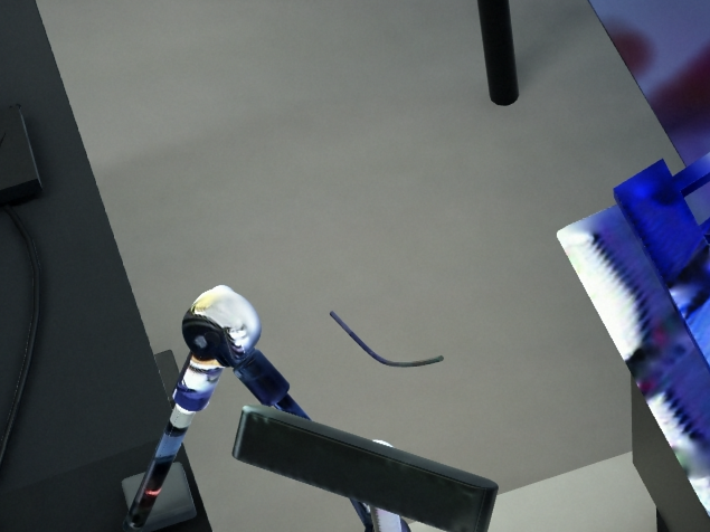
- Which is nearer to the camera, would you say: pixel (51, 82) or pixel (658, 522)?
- Pixel (51, 82)
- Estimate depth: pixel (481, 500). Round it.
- 1.5 metres
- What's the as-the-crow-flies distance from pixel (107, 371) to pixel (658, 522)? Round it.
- 0.8 metres
